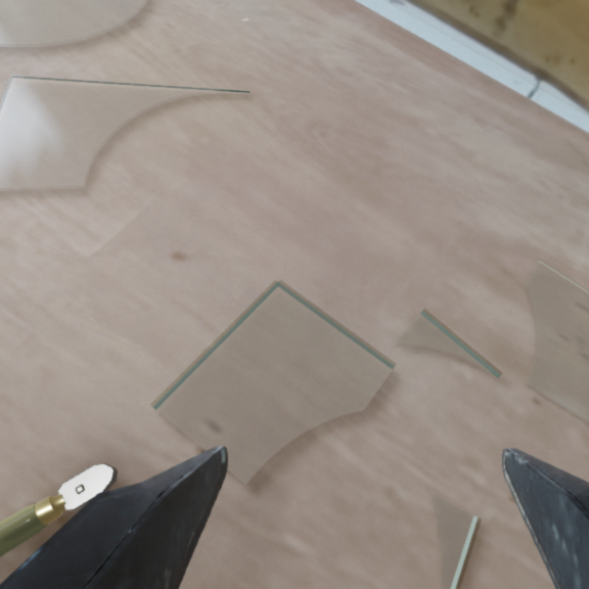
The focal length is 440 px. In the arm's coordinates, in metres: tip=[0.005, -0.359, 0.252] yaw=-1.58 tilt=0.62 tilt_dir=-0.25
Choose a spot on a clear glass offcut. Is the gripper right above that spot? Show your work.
Clear glass offcut: pixel (53, 128)
Where the gripper would land: (314, 497)
Gap right in the image ≈ -0.220 m
Gap up in the image ≈ 0.264 m
Image right, in the arm's axes = (cos(yaw), sin(yaw)) = (cos(-1.58), sin(-1.58)) = (-0.009, -1.000)
Image up, in the arm's axes = (-sin(yaw), cos(yaw)) = (1.000, -0.009)
Move = gap right × image right + gap up × image up = -0.220 × (-0.009, -1.000) + 0.264 × (1.000, -0.009) = (0.266, 0.218) m
Target = tip + move = (0.005, -0.359) + (0.266, 0.218) = (0.271, -0.141) m
Distance to move = √(0.266² + 0.218²) = 0.344 m
Lined up (within 0.02 m)? 0.344 ≥ 0.02, so no
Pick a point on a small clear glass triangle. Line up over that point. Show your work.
Small clear glass triangle: pixel (432, 332)
Where the gripper would land: (314, 497)
Gap right in the image ≈ 0.080 m
Gap up in the image ≈ 0.109 m
Image right, in the arm's axes = (cos(yaw), sin(yaw)) = (cos(-1.58), sin(-1.58)) = (-0.009, -1.000)
Image up, in the arm's axes = (-sin(yaw), cos(yaw)) = (1.000, -0.009)
Move = gap right × image right + gap up × image up = 0.080 × (-0.009, -1.000) + 0.109 × (1.000, -0.009) = (0.108, -0.081) m
Target = tip + move = (0.005, -0.359) + (0.108, -0.081) = (0.113, -0.440) m
Distance to move = √(0.108² + (-0.081)²) = 0.135 m
Lined up before the move (within 0.02 m)? 0.135 ≥ 0.02, so no
